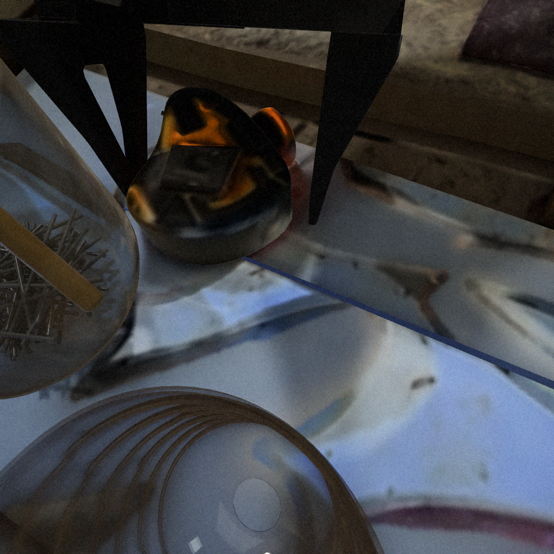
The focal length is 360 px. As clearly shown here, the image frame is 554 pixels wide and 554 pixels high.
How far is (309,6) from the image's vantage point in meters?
0.10

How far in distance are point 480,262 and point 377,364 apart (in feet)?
0.24

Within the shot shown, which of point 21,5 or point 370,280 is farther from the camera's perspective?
point 21,5

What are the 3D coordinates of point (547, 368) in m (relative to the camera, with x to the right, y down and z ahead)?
(0.113, 0.039, 0.149)

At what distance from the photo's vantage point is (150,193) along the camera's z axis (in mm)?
154

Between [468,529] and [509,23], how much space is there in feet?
0.86

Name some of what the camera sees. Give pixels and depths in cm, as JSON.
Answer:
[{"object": "tape measure", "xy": [196, 160], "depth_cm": 15.6}]

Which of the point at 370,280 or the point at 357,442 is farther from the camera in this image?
the point at 370,280

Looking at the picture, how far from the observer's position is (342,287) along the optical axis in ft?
0.56

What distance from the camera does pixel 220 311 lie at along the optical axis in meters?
0.16

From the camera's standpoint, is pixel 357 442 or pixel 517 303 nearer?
pixel 357 442

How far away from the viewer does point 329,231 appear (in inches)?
7.12

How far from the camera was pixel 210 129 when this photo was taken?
0.17 meters

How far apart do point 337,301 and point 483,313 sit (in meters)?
0.07

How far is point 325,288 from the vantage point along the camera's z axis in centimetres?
17.0

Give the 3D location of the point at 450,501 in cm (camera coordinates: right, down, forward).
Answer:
(6.3, 8.1, 12.8)

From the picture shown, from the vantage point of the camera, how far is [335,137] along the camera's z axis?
126mm

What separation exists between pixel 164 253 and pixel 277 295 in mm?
62
